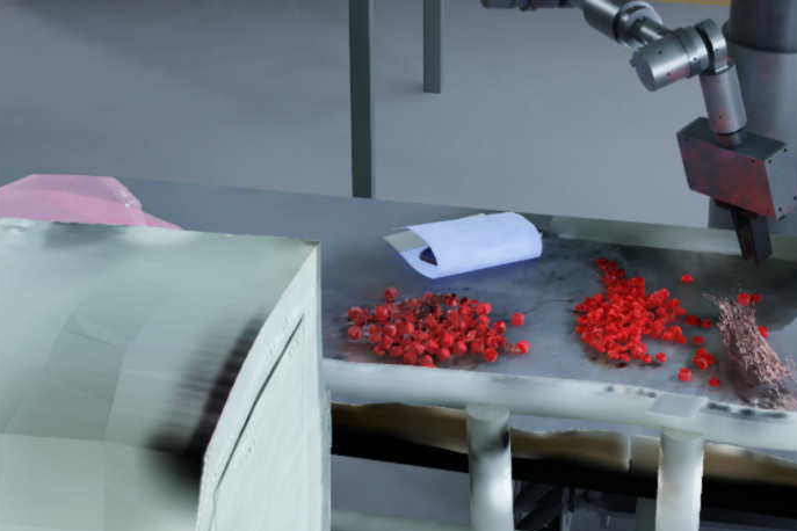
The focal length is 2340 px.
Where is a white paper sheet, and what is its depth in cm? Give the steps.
Pixel: (485, 247)
Endpoints: (402, 255), (538, 231)
Size in the image = √((538 - 402)² + (255 - 231)²) = 138 px
Actual size ≈ 17.6 cm
Distance = focal length · actual size / size in the image = 2340 · 17.6 / 138 = 298.4 cm
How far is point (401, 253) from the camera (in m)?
3.003
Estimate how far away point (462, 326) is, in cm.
280.2
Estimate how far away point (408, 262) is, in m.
2.981
